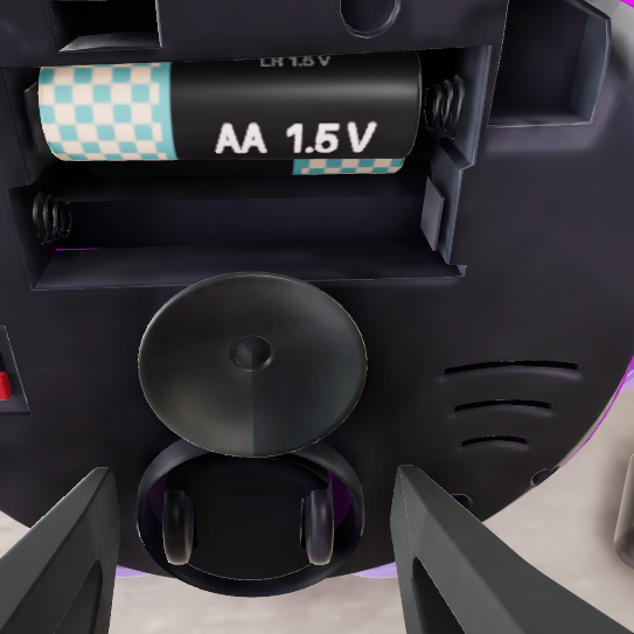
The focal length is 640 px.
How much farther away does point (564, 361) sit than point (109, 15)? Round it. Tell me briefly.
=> 2 cm, approximately.
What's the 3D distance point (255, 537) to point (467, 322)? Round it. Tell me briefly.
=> Looks like 6 cm.
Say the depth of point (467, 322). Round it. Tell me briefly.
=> Around 10 cm.
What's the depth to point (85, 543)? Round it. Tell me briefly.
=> Approximately 9 cm.
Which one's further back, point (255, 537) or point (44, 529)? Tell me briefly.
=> point (255, 537)
